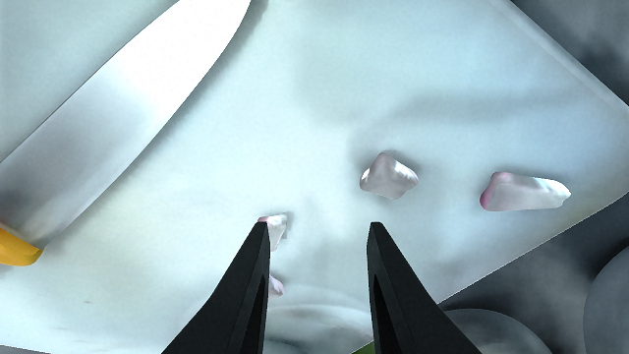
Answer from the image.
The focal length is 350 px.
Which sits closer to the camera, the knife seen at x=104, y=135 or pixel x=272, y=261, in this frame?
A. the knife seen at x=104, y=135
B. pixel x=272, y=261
A.
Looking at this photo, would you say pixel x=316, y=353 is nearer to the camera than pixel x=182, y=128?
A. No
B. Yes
A.
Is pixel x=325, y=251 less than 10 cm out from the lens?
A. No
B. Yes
A.
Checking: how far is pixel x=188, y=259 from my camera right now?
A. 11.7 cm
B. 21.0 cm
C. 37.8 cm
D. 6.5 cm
B.
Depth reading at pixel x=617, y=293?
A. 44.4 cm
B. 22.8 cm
B.
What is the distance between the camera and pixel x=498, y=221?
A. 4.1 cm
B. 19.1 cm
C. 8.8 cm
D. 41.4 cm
B.
